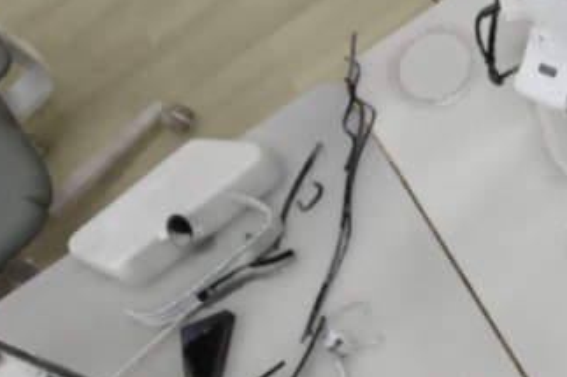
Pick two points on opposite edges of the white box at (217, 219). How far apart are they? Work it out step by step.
Real size ≈ 24.7 cm
Edge pixels: (136, 285), (282, 167)
Size in pixels = √((282 − 136)² + (285 − 167)²) = 188 px
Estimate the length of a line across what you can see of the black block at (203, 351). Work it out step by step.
Real size ≈ 5.7 cm
Edge pixels: (182, 351), (227, 351)
Size in pixels = 227 − 182 = 45 px
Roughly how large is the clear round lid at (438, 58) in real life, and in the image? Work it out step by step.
Real size ≈ 12.3 cm
Edge pixels: (400, 98), (466, 31)
Size in pixels = √((466 − 400)² + (98 − 31)²) = 94 px
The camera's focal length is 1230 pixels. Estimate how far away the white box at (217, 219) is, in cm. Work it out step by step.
Distance = focal length × real size ÷ size in pixels = 1230 × 24.7 ÷ 188 = 161.6 cm
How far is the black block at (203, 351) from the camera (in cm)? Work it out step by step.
Distance = focal length × real size ÷ size in pixels = 1230 × 5.7 ÷ 45 = 155.8 cm
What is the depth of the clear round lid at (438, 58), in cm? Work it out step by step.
Distance = focal length × real size ÷ size in pixels = 1230 × 12.3 ÷ 94 = 160.9 cm
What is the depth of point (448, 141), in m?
1.56
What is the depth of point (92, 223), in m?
1.59
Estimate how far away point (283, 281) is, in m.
1.56
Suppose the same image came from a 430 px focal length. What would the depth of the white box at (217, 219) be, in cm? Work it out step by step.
Distance = focal length × real size ÷ size in pixels = 430 × 24.7 ÷ 188 = 56.5 cm
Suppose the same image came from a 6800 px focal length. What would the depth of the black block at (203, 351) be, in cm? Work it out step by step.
Distance = focal length × real size ÷ size in pixels = 6800 × 5.7 ÷ 45 = 861.3 cm
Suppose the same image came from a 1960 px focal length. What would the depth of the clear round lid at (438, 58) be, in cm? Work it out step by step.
Distance = focal length × real size ÷ size in pixels = 1960 × 12.3 ÷ 94 = 256.5 cm
